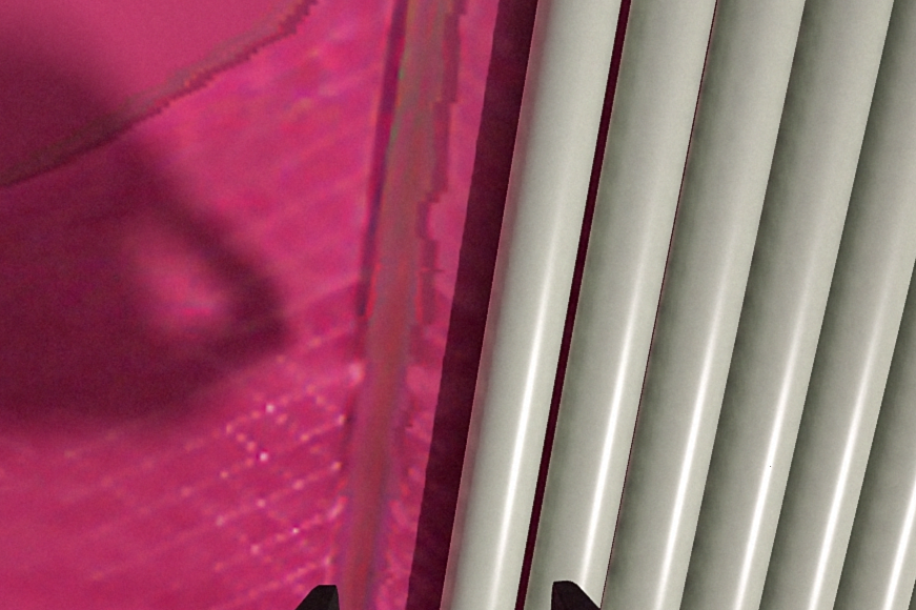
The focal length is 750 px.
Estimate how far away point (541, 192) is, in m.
0.158
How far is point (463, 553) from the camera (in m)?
0.171
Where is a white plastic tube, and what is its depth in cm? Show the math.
Location: (574, 32)
Endpoints: (487, 316), (563, 328)
Size in pixels = sqrt((563 - 487)^2 + (328 - 316)^2) = 77 px
Actual size: about 1.7 cm
Distance = focal length * actual size / size in pixels = 750 * 1.7 / 77 = 16.6 cm
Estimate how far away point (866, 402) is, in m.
0.164
